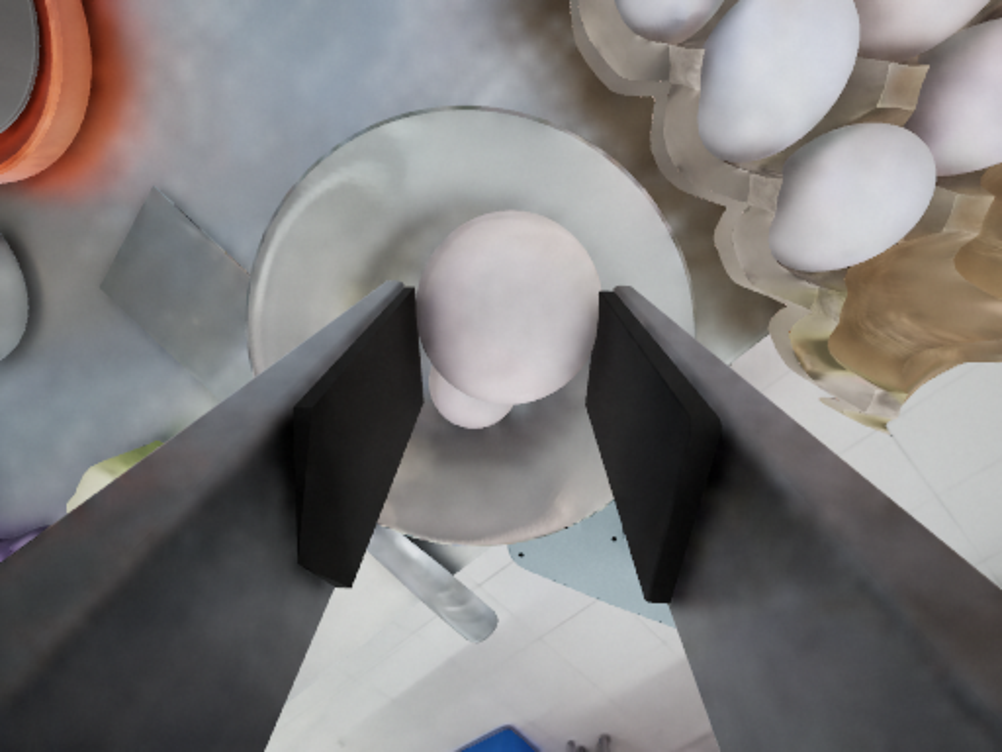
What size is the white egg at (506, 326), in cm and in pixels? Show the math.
True size ~ 4.0 cm
Edges: (501, 405), (514, 209)
Apparent size = sqrt((514 - 501)**2 + (405 - 209)**2) = 196 px
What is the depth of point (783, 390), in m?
1.126
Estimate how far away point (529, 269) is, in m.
0.076
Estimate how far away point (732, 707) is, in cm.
3.8
